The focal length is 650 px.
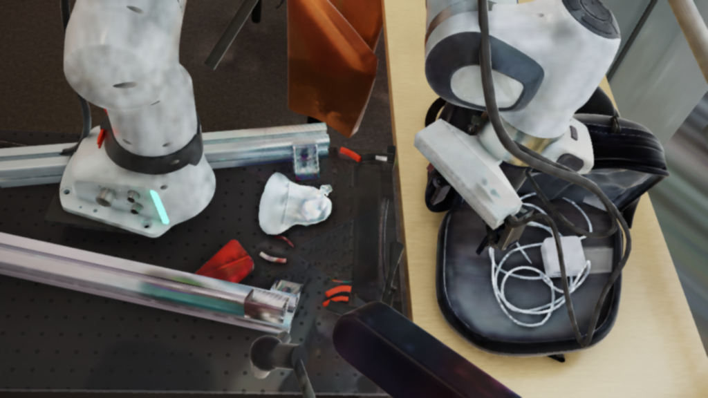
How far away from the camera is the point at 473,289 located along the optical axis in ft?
3.252

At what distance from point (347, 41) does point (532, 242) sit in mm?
641

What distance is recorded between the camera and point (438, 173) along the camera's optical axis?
33.07 inches

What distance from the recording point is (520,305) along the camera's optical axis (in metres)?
0.974

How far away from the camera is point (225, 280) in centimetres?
94.5

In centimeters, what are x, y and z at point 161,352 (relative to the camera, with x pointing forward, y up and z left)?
(89.2, -21.2, 26.6)

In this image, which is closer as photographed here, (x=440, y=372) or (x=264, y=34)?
(x=440, y=372)

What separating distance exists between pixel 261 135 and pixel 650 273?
0.688 metres

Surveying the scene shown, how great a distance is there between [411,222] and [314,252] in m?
0.177

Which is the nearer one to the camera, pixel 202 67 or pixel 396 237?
pixel 396 237

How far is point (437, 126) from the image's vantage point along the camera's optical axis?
707mm

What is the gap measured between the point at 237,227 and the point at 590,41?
0.622 m

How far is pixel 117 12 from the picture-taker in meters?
0.634

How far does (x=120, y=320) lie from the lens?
912 millimetres

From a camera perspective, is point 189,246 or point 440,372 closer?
point 440,372

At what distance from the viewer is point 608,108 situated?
1.032 meters

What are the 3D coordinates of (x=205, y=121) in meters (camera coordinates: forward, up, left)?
(2.123, 0.253, 0.490)

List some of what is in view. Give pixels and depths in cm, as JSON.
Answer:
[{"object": "white charging cable", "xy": [547, 282], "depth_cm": 97.6}]
